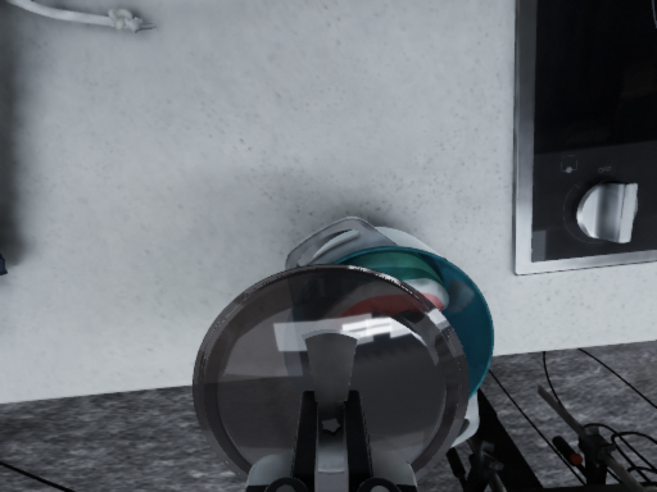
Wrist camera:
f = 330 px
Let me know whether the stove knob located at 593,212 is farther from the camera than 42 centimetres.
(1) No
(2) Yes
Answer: 1
